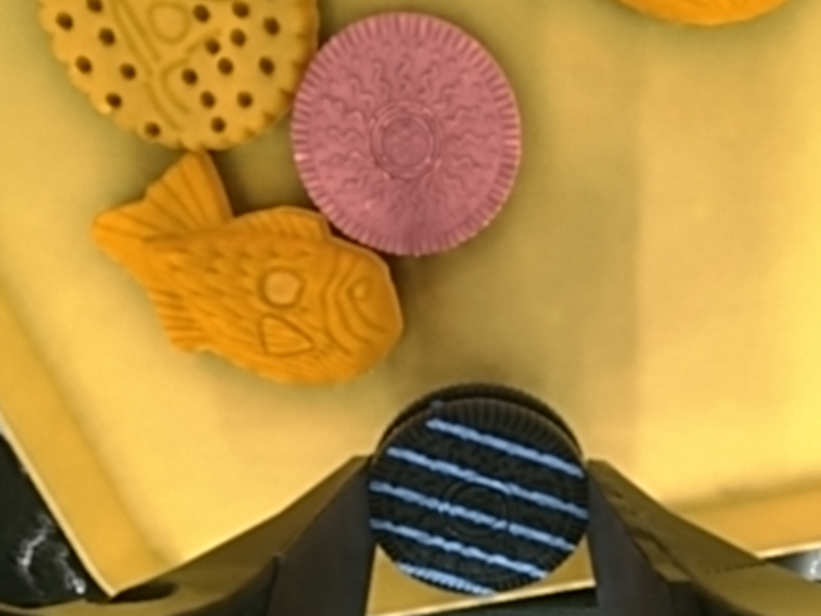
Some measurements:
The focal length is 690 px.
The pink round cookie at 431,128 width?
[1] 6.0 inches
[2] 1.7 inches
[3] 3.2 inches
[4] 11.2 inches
[2]
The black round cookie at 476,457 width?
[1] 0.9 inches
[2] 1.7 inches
[2]
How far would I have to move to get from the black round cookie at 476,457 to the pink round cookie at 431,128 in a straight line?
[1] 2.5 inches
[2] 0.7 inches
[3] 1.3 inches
[1]
